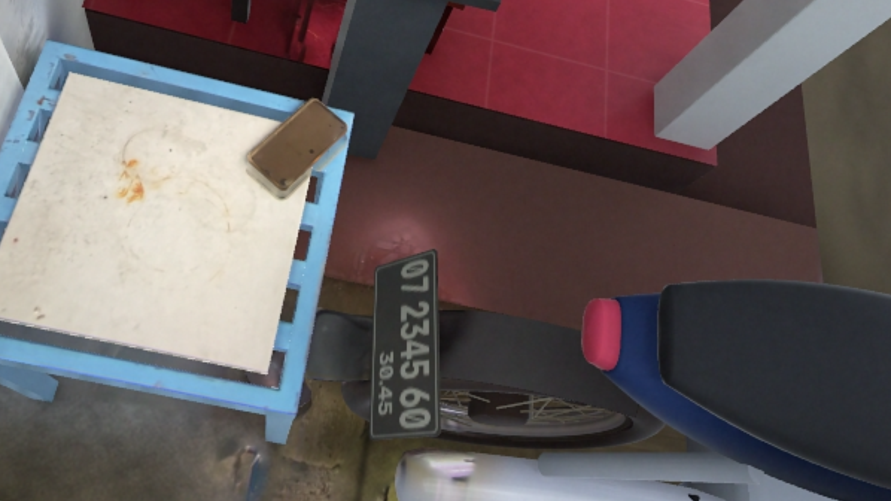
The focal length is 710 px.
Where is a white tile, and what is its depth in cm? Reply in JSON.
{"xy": [154, 197], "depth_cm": 101.4}
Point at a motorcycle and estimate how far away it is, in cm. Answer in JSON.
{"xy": [821, 363], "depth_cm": 77.2}
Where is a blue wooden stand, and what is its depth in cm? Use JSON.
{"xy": [54, 66], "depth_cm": 107.2}
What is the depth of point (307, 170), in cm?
108.0
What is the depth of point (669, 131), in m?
1.606
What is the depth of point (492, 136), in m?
1.667
